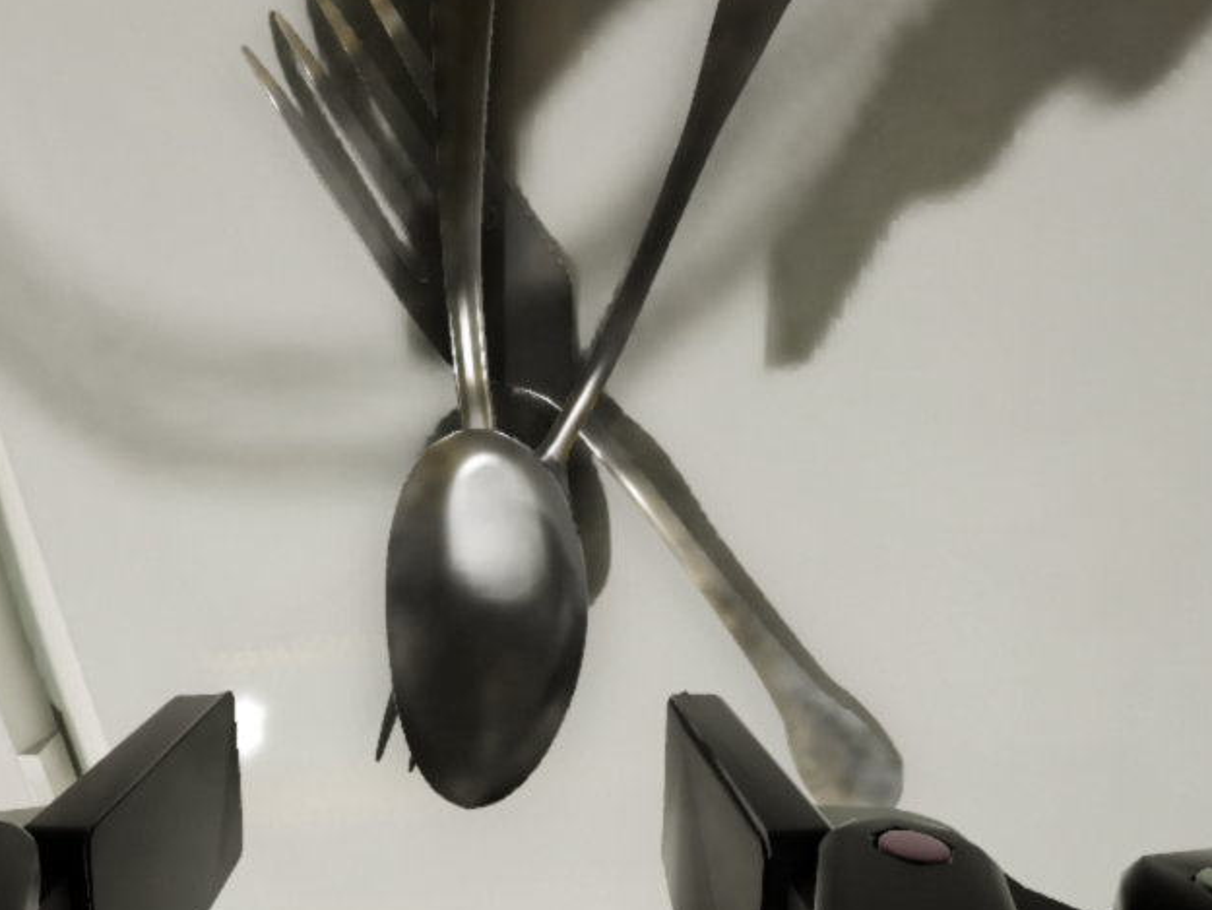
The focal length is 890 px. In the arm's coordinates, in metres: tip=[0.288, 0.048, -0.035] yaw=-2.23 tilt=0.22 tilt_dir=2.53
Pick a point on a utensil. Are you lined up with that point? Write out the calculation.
Utensil: pixel (844, 749)
Spot straight below the gripper: (458, 581)
Error right in the picture ≈ 0.077 m
Error up in the picture ≈ -0.036 m
Picture right, in the arm's axes = (cos(yaw), sin(yaw)) = (cos(-2.23), sin(-2.23)) = (-0.612, -0.790)
Picture up, in the arm's axes = (-sin(yaw), cos(yaw)) = (0.790, -0.612)
Move = error right × picture right + error up × picture up = 0.077 × (-0.612, -0.790) + (-0.036) × (0.790, -0.612) = (-0.076, -0.039) m
Target = tip + move = (0.288, 0.048) + (-0.076, -0.039) = (0.212, 0.009) m
Length of the move = √((-0.076)² + (-0.039)²) = 0.085 m
Lined up (within 0.02 m)? 0.085 ≥ 0.02, so no
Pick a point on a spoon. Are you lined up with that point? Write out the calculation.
Spoon: pixel (491, 577)
Spot straight below the gripper: (458, 581)
Error right in the picture ≈ 0.006 m
Error up in the picture ≈ 0.002 m
Picture right, in the arm's axes = (cos(yaw), sin(yaw)) = (cos(-2.23), sin(-2.23)) = (-0.612, -0.790)
Picture up, in the arm's axes = (-sin(yaw), cos(yaw)) = (0.790, -0.612)
Move = error right × picture right + error up × picture up = 0.006 × (-0.612, -0.790) + 0.002 × (0.790, -0.612) = (-0.002, -0.006) m
Target = tip + move = (0.288, 0.048) + (-0.002, -0.006) = (0.286, 0.042) m
Length of the move = √((-0.002)² + (-0.006)²) = 0.006 m
Lined up (within 0.02 m)? 0.006 < 0.02, so yes
